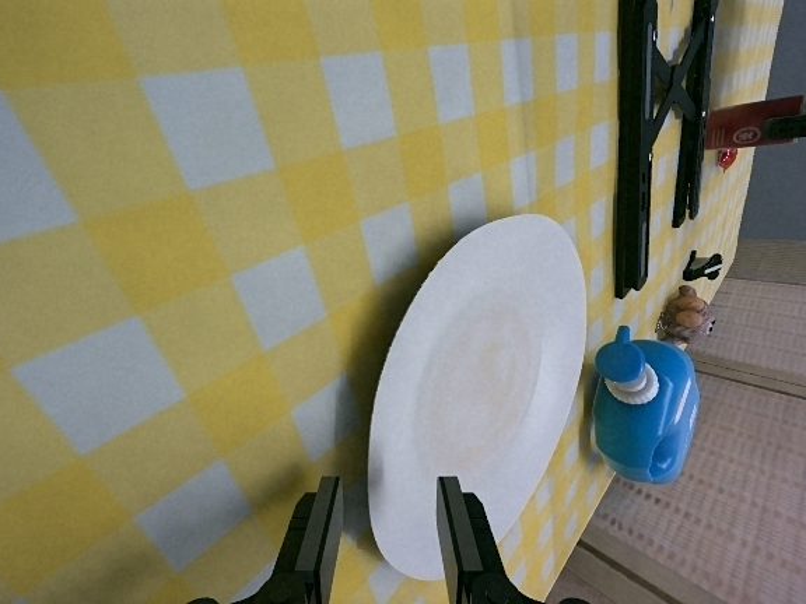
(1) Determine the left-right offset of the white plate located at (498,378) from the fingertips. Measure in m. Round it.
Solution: Approximately 0.07m to the right.
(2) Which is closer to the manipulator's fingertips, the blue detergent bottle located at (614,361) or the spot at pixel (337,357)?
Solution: The spot at pixel (337,357) is closer.
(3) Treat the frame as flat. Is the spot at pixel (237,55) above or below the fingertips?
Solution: The spot at pixel (237,55) appears above the fingertips in the frame.
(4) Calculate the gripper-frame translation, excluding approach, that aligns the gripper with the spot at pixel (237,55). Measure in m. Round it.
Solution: Adjust 0.04m to the left and 0.14m up.
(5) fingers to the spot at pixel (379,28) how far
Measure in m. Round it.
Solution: It measures 0.17m.
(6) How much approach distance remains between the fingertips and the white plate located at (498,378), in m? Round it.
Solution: 0.10m from the fingertips.
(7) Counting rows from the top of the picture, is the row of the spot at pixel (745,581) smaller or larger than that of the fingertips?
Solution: The row number is larger for the spot at pixel (745,581).
